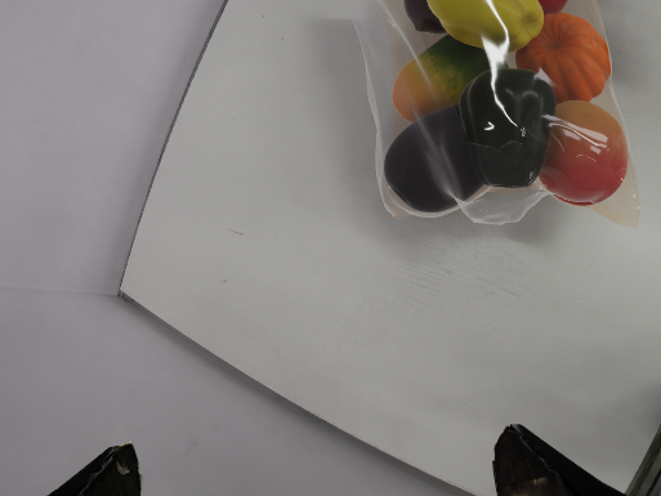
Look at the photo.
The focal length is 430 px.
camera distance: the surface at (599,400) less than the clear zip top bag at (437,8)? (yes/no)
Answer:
no
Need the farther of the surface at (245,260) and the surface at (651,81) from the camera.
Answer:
the surface at (245,260)
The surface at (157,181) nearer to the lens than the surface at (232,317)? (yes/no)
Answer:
no
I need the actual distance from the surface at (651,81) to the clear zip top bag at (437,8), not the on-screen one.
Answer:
0.286 meters
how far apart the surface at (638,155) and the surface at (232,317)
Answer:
0.483 meters
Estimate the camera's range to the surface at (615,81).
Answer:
0.345 meters
